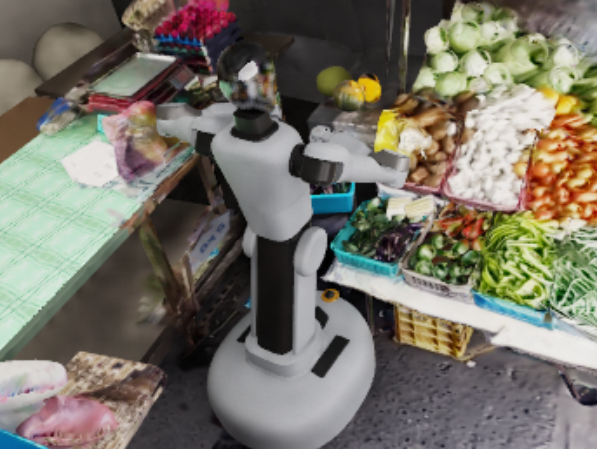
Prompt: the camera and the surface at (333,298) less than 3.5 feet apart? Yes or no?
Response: no

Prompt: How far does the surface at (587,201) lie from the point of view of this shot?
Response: 7.3 feet

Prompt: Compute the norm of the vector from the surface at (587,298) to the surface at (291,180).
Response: 3.4 feet

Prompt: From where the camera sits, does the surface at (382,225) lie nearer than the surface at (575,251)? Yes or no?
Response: no

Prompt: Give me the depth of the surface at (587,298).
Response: 6.7 feet

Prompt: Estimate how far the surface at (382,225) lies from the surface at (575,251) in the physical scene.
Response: 2.5 feet

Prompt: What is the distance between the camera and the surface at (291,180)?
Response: 6.5 feet

